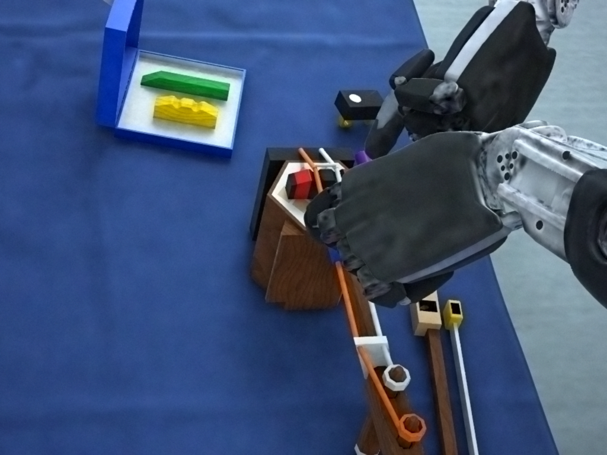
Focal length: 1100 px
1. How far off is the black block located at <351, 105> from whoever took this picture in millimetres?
961 mm
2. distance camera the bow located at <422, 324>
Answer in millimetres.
826 mm
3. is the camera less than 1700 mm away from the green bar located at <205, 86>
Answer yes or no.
yes
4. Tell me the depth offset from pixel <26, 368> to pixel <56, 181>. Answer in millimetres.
127 mm
